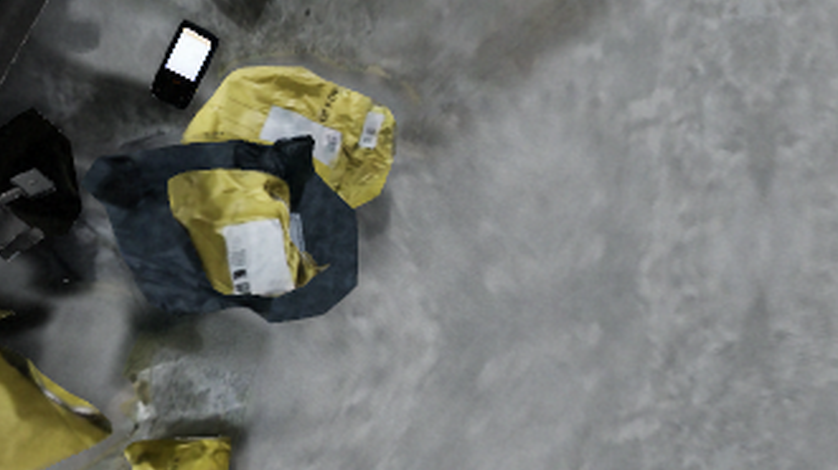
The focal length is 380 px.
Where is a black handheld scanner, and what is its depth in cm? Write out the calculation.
Position in the image: (173, 74)
Endpoints: (165, 103), (203, 28)
Apparent span = sqrt((203 - 165)**2 + (103 - 28)**2) = 84 px
Real span ~ 16.9 cm
Distance from the camera = focal length * real span / apparent span = 380 * 16.9 / 84 = 76.5 cm
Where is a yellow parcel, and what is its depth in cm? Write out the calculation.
Position in the image: (255, 227)
Endpoints: (214, 170), (279, 295)
Apparent span = sqrt((279 - 214)**2 + (295 - 170)**2) = 141 px
Real span ~ 23.0 cm
Distance from the camera = focal length * real span / apparent span = 380 * 23.0 / 141 = 62.0 cm
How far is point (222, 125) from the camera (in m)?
0.743
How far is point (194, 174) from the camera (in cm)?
60.5
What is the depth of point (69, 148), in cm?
72.9
